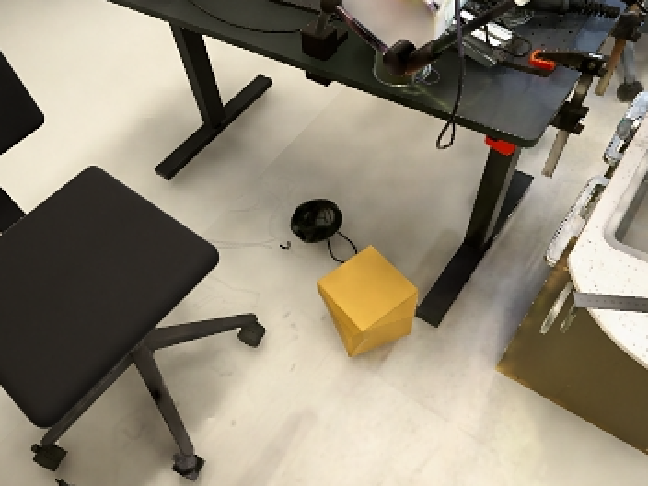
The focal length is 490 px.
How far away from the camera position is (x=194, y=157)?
5.876 feet

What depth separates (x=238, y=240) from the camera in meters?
1.56

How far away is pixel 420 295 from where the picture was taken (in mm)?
1402

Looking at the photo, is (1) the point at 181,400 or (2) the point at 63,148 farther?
(2) the point at 63,148

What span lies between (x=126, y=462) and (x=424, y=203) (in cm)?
113.1

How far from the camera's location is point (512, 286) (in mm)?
1402

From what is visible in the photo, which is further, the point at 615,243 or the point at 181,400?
the point at 181,400

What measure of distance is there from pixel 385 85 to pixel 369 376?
2.452ft

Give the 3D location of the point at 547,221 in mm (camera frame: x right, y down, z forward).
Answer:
(656, -60, 1520)

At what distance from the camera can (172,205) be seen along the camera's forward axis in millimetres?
1663

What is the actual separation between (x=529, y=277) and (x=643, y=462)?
0.50 meters

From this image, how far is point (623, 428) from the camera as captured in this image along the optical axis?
1.12m

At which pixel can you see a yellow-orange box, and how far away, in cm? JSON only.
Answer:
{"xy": [367, 286], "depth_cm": 122.4}

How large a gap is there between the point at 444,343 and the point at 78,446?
3.245ft

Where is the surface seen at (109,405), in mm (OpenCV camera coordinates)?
(-577, 438, 1263)

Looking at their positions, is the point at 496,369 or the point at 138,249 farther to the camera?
the point at 496,369

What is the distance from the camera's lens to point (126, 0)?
1084mm

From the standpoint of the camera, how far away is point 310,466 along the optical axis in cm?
115.3
